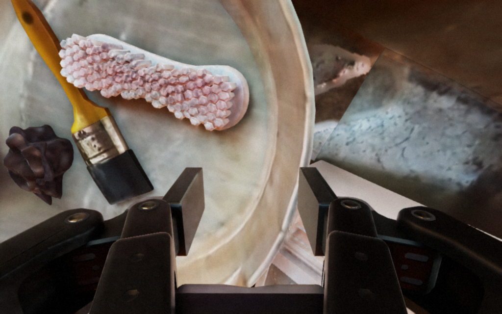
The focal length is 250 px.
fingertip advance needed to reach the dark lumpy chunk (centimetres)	12.2
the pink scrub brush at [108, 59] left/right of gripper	left
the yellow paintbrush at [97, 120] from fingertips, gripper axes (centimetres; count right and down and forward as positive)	[-15.8, -1.0, 14.0]
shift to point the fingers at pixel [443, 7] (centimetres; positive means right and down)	[12.1, -9.3]
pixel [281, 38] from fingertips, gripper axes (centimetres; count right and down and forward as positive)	[2.0, -7.7, 6.7]
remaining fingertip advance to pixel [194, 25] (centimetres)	13.8
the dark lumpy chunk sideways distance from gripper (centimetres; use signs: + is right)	-21.7
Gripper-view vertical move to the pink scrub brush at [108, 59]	up
